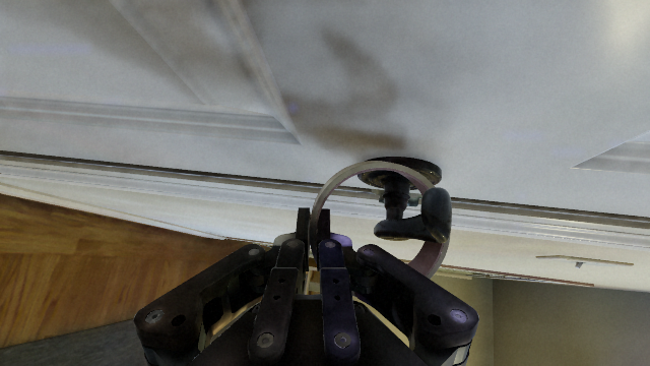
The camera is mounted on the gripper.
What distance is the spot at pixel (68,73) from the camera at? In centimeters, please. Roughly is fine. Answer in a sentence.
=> The camera sees the spot at pixel (68,73) at a depth of 16 centimeters.
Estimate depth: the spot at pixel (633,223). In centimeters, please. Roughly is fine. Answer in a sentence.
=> The distance between the lens and the spot at pixel (633,223) is 27 centimeters.
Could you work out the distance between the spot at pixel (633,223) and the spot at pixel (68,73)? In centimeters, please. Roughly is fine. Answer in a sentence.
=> The distance separating the spot at pixel (633,223) and the spot at pixel (68,73) is roughly 45 centimeters.
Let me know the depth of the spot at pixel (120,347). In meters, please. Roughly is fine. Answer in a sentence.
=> Relative to the camera, the spot at pixel (120,347) sits at a depth of 1.15 meters.
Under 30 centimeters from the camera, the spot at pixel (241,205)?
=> no
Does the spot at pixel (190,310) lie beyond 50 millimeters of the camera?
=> yes
